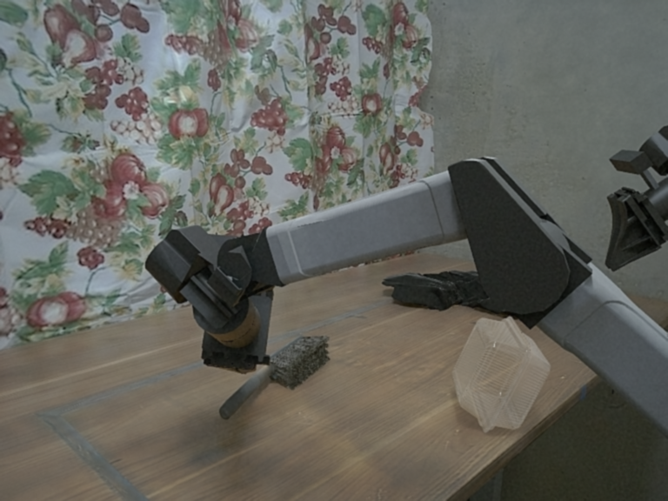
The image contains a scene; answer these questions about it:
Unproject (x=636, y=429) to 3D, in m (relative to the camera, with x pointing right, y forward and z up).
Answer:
(0.774, 1.440, -0.458)

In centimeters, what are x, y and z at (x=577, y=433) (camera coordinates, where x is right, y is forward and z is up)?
(67.0, 155.0, -50.5)

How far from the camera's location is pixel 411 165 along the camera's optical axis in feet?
5.545

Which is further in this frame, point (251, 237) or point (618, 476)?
point (618, 476)

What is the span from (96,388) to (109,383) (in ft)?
0.071

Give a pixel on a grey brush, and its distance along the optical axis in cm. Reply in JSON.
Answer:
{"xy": [306, 350], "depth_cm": 88.8}

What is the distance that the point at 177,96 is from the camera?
3.599ft

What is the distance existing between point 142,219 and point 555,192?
3.483 feet

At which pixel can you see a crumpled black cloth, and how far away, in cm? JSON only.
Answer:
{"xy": [450, 294], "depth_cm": 125.6}

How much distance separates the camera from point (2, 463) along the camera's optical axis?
63.1cm

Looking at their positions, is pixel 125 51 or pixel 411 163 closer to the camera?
pixel 125 51

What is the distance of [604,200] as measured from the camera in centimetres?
142.8

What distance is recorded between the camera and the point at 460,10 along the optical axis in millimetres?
1646

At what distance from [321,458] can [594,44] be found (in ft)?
4.104

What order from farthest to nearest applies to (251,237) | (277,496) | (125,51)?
(125,51) → (277,496) → (251,237)

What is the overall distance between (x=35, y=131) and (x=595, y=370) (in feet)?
2.973

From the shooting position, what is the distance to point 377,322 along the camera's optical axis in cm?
113.9

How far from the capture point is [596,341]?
417 mm

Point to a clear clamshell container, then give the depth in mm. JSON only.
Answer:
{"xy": [515, 377], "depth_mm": 707}

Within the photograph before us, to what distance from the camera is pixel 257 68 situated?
49.18 inches
